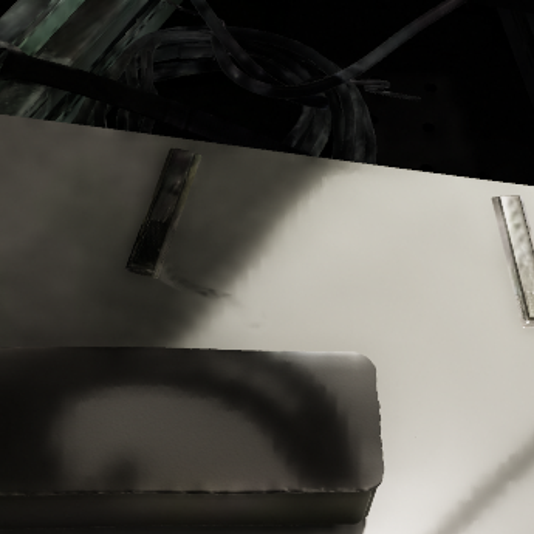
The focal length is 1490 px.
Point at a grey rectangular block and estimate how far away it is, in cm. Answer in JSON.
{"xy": [220, 462], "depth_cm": 46.5}
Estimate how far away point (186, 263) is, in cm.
54.3
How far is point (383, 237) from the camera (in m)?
0.559
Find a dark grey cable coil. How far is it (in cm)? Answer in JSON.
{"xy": [237, 48], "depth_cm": 62.9}
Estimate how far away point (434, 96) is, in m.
0.677
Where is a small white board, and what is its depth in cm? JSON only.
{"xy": [530, 517], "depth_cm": 49.9}
